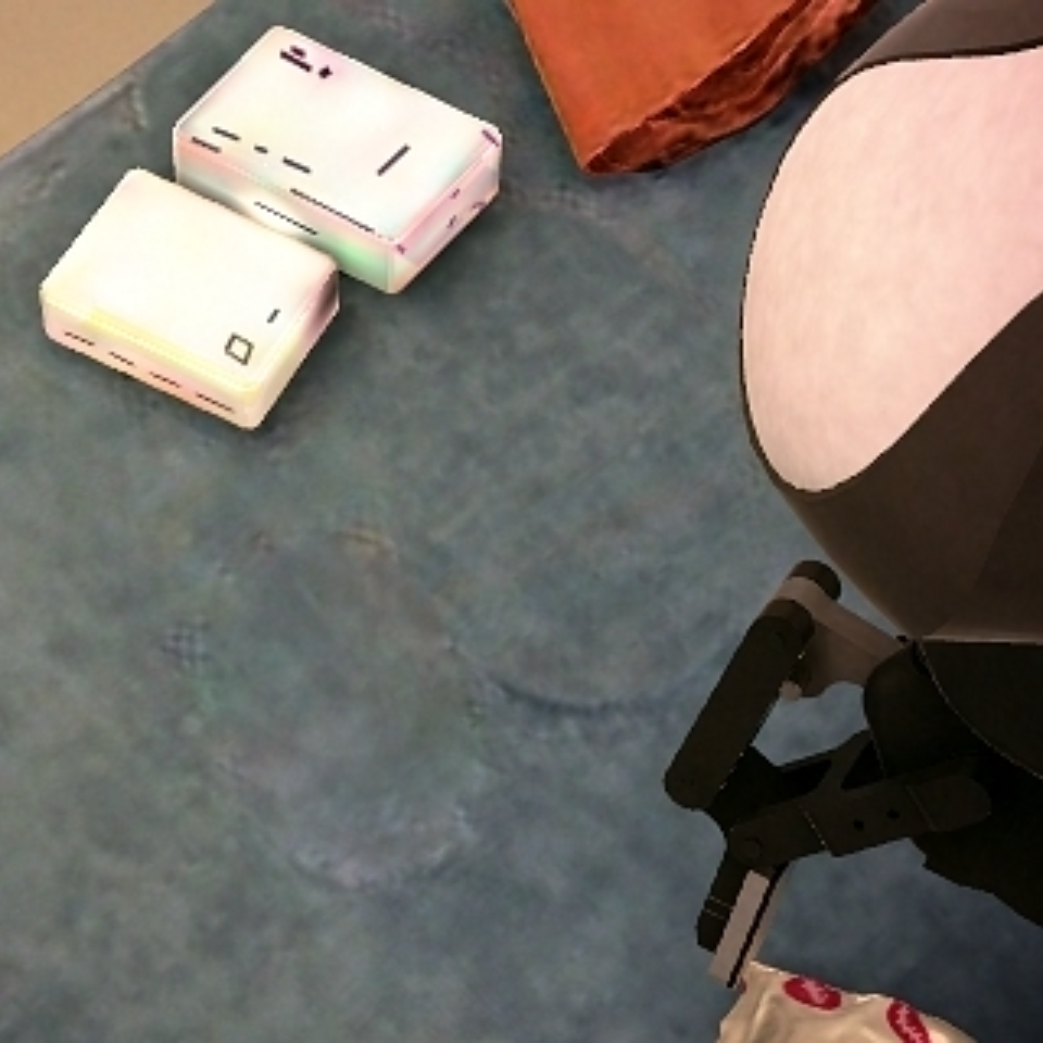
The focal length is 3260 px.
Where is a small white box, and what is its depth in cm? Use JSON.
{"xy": [220, 340], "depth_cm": 91.2}
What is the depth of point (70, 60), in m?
1.964
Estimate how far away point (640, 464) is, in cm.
91.5
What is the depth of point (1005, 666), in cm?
63.4
